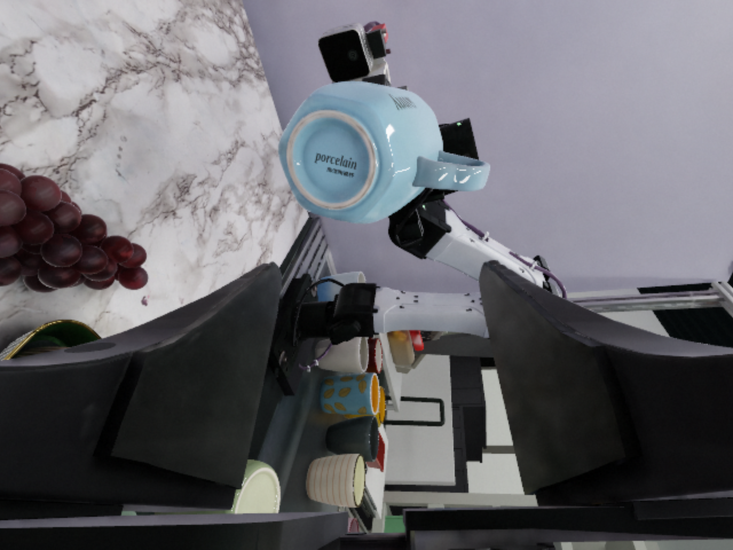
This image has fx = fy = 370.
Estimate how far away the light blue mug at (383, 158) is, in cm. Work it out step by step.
Real size ≈ 7.0 cm
Edges: (359, 81), (399, 209)
Size in pixels = √((399 − 359)² + (209 − 81)²) = 134 px
Depth = focal length × real size / size in pixels = 370 × 7.0 / 134 = 19.3 cm
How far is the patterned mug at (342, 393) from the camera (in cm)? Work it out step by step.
Real size ≈ 13.8 cm
Edges: (318, 393), (379, 393)
Size in pixels = 379 − 318 = 61 px
Depth = focal length × real size / size in pixels = 370 × 13.8 / 61 = 83.7 cm
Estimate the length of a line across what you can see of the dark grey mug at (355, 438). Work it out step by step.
Real size ≈ 12.6 cm
Edges: (325, 438), (379, 438)
Size in pixels = 379 − 325 = 54 px
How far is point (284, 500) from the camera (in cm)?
60.9
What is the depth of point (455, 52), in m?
0.66
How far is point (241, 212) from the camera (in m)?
0.54
